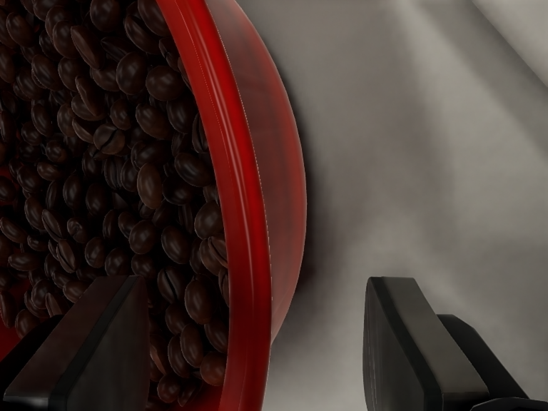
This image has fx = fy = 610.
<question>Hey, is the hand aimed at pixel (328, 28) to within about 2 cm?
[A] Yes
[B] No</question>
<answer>[B] No</answer>
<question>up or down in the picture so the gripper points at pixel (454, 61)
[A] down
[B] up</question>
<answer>[B] up</answer>
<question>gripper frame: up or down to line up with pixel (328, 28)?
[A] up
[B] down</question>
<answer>[A] up</answer>
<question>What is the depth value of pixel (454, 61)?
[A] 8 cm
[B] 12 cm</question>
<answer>[B] 12 cm</answer>
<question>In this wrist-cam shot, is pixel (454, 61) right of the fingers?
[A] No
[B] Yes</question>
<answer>[B] Yes</answer>
